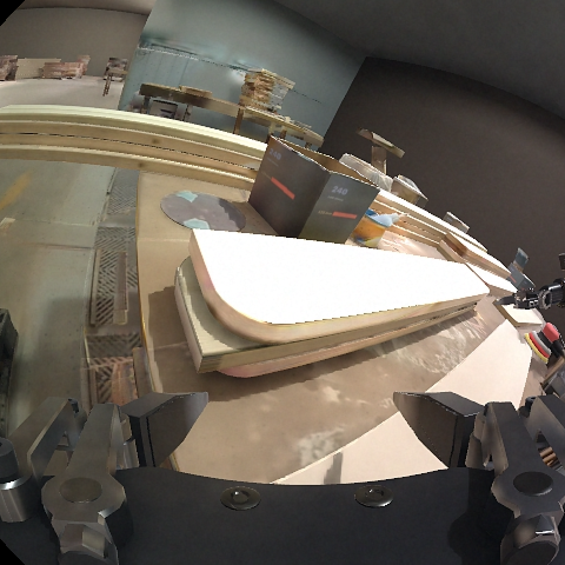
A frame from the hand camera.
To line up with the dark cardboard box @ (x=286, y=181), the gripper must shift left.
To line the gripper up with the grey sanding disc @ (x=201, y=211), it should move 12.7 cm left and 17.6 cm up.
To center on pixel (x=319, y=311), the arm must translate right.
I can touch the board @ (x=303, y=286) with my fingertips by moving 0.2 cm right, 6.2 cm up and 6.0 cm forward.
